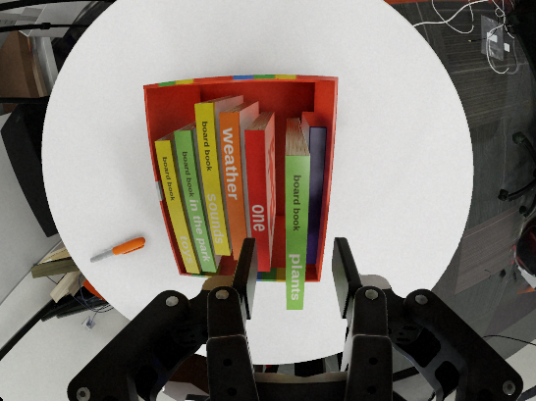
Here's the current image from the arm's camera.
Measured against the claw, the spot at pixel column 229, row 272 lies left.
For the fingertips to be even with the spot at pixel column 361, row 28, the arm must advance 111 millimetres.
Relative to where the gripper currently aims, the spot at pixel column 355, row 62 lies 55 millimetres to the right and 108 millimetres up.
To be in line with the spot at pixel column 361, row 28, the fingertips should slide 60 millimetres to the right.
The fingertips would come level with the spot at pixel column 229, row 272 after a forward move of 29 millimetres.
The forward offset of the spot at pixel column 355, row 62 from the gripper's fingertips along the tool axis is 112 millimetres.
